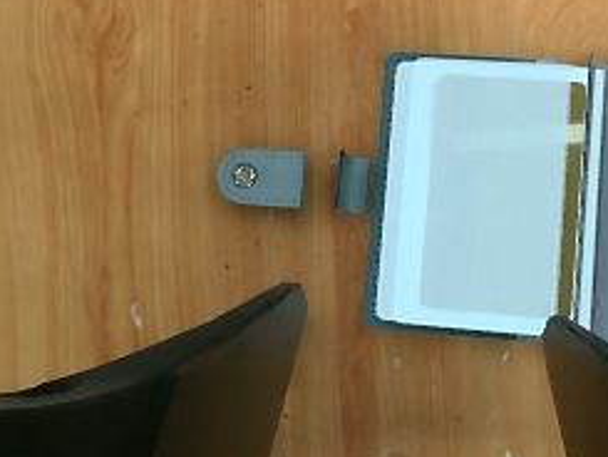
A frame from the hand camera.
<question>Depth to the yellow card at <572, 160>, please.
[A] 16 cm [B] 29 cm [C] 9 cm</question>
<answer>A</answer>
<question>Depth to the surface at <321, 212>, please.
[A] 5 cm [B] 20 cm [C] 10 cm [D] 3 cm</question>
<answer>B</answer>
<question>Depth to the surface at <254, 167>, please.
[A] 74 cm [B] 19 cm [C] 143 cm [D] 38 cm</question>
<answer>B</answer>
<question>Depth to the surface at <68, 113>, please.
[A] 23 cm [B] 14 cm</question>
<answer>A</answer>
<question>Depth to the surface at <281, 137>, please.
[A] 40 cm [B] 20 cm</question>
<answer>B</answer>
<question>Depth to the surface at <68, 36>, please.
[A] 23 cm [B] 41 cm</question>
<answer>A</answer>
